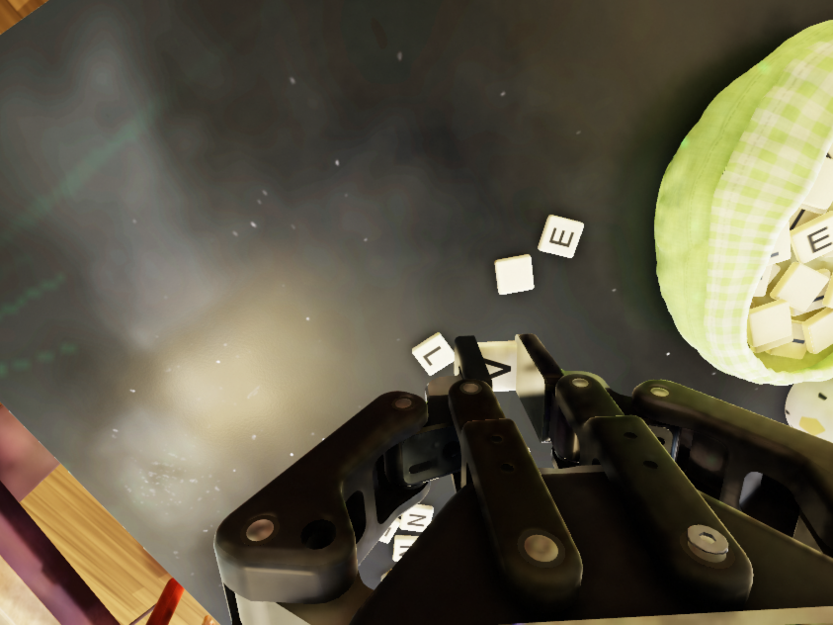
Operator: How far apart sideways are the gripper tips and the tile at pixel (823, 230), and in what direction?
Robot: right 6.0 in
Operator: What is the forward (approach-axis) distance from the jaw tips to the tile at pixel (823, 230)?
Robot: approx. 1.8 in
